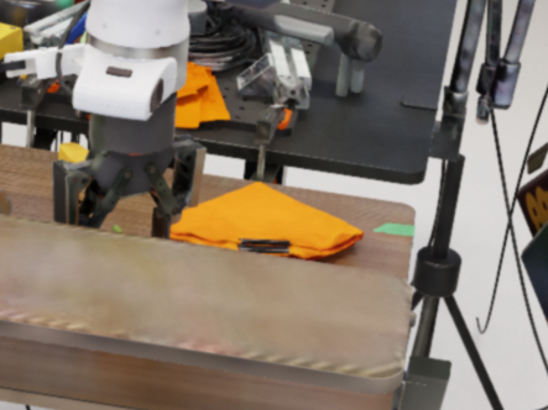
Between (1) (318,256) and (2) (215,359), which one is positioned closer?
(2) (215,359)

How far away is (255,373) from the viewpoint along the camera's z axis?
46.03 inches

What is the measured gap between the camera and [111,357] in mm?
1379

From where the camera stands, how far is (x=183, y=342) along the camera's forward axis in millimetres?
1174

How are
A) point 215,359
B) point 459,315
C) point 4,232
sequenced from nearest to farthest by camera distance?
point 215,359, point 4,232, point 459,315

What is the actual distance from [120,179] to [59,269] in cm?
16.5

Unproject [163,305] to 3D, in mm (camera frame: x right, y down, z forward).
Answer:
(-83, 76, 1215)

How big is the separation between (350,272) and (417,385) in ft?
0.430

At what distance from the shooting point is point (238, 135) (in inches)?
70.81

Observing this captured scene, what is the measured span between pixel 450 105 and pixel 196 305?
76.6 cm

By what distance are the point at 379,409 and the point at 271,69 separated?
60.8cm

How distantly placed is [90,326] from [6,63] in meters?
0.314

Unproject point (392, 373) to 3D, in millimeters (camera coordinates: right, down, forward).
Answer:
(86, 123, 1166)

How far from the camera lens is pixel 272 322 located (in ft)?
3.967

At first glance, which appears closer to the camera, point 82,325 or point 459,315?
point 82,325

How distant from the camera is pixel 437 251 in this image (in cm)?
210.9

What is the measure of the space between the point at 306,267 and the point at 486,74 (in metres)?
0.636

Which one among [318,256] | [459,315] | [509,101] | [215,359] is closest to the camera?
[215,359]

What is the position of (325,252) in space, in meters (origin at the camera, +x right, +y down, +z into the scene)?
(0.050, 0.046, 1.556)

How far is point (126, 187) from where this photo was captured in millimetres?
1406

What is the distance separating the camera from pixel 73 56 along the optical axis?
140.8 cm

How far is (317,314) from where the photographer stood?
4.022 ft
